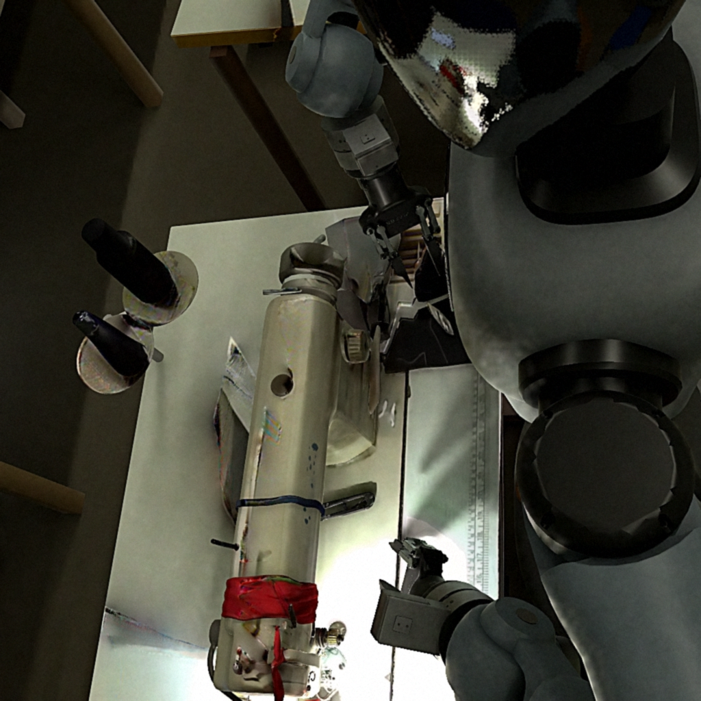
point-to-point distance the full thread cone at [126, 252]–the black thread snips at [371, 500] (centimetres): 43.4
width of the full thread cone at [126, 252] (centimetres): 5.3
